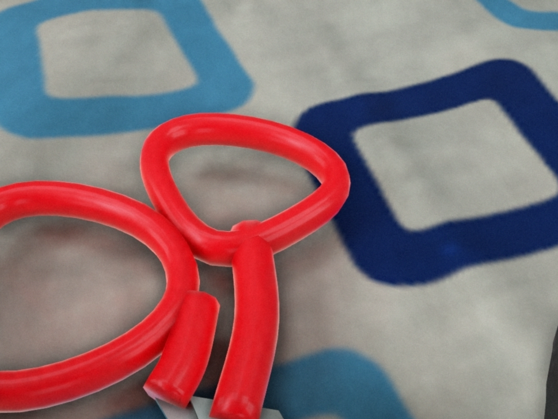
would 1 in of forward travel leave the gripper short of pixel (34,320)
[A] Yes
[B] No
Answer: [B]
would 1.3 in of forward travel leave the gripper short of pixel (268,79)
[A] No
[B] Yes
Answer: [B]
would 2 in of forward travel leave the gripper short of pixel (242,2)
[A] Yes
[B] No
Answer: [A]
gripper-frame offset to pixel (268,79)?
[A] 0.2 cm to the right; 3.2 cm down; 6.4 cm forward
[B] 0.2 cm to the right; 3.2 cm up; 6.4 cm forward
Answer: [B]
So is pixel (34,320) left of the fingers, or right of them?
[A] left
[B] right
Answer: [A]
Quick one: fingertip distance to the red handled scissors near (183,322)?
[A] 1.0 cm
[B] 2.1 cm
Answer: [A]
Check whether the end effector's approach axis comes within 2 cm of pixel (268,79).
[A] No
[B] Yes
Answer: [A]
